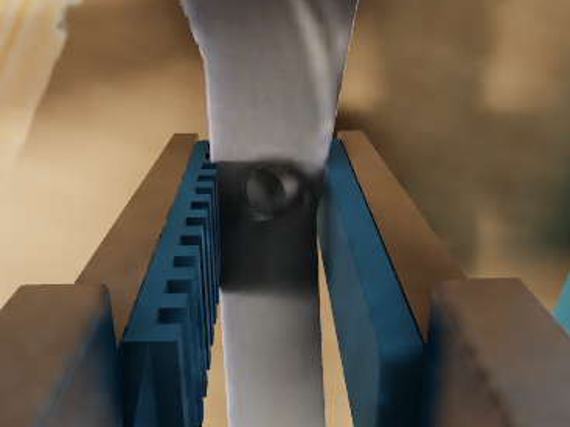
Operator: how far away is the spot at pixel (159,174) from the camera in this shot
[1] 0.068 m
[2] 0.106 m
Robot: [1]
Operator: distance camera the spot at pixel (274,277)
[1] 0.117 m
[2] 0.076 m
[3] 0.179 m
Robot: [2]
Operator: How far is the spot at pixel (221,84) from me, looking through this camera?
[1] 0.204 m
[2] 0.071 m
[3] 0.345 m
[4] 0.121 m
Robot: [2]
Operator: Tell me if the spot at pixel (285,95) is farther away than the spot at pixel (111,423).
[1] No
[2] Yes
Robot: [2]
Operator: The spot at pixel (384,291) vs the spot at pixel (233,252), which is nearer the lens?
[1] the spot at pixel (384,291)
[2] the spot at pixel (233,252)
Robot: [1]
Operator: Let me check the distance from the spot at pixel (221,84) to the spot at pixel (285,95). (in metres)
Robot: 0.008 m
